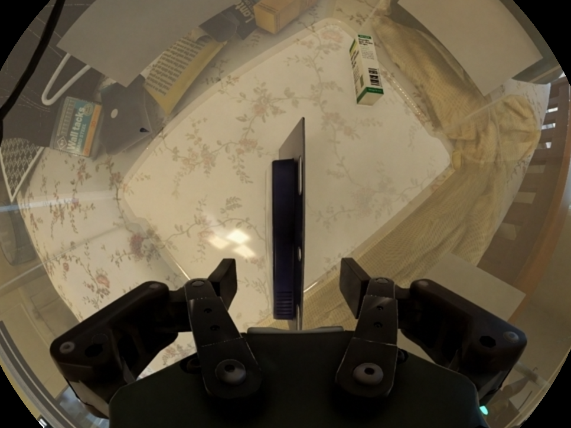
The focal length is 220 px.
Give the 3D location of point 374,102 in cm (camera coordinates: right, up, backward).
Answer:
(11.7, 14.8, -24.8)

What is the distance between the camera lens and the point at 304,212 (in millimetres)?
148

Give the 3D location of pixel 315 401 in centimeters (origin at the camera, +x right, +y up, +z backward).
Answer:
(0.6, -3.7, -3.2)

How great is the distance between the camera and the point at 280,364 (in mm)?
44

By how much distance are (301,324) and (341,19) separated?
1.361 ft

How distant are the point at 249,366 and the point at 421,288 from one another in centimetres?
7.4

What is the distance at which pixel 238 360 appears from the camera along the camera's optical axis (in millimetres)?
37

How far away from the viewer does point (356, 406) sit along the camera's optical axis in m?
0.027

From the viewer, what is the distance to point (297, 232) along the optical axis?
0.547 feet

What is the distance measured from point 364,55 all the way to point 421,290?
27.7cm

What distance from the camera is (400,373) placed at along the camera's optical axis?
37 mm

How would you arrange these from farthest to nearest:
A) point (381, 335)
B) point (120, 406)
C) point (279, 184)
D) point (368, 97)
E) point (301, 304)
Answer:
point (368, 97) → point (279, 184) → point (301, 304) → point (381, 335) → point (120, 406)

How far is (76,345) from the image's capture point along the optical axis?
3.2 centimetres

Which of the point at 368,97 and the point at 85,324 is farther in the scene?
the point at 368,97

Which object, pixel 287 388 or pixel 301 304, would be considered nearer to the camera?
pixel 287 388

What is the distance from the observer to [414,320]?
75 mm

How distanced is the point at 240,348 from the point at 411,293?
0.074 metres
